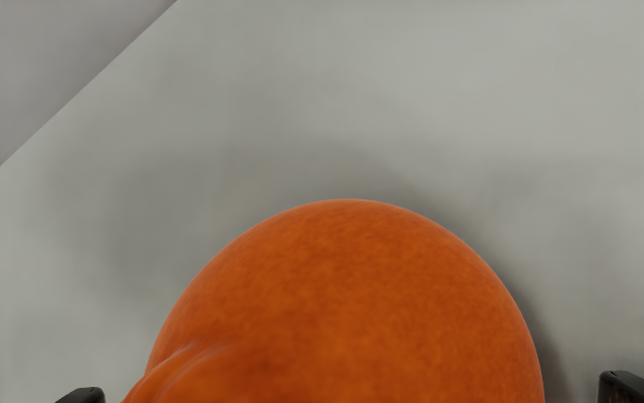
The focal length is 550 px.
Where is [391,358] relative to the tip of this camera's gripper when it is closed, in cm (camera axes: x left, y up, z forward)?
(-0.5, 2.1, -3.1)

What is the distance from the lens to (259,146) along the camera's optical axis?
6.80 inches

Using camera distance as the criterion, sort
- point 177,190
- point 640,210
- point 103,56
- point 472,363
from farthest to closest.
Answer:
1. point 103,56
2. point 177,190
3. point 640,210
4. point 472,363

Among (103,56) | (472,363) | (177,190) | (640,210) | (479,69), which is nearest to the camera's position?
(472,363)

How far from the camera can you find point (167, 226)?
0.179 metres

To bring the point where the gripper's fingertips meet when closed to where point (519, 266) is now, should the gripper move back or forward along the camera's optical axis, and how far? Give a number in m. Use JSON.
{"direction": "forward", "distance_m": 0.022}

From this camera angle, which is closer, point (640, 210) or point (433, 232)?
point (433, 232)

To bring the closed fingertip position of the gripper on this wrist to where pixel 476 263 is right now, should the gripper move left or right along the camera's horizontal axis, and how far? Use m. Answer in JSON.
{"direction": "right", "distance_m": 0.024}

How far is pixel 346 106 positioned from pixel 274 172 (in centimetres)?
3.0

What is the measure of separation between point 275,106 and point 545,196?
8.4 cm

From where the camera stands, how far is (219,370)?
0.079 meters

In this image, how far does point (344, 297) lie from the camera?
9.0 centimetres

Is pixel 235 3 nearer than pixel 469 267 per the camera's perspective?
No

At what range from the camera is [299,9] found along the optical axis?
17.8 cm

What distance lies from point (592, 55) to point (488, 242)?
0.179ft

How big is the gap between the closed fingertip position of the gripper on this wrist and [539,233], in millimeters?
65

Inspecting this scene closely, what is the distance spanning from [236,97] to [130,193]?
1.94 inches

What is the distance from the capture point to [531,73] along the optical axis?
0.481ft

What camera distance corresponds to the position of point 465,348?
92 mm

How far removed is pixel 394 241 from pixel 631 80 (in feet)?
0.269

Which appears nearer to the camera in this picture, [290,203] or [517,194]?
[517,194]

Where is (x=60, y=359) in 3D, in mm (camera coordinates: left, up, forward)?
(87, -52, 184)

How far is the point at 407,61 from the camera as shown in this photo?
6.31 inches

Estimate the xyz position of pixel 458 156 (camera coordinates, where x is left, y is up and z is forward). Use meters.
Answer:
(-0.037, 0.012, 0.149)

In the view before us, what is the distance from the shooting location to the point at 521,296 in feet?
0.448

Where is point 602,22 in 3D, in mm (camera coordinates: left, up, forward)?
(-72, 46, 143)
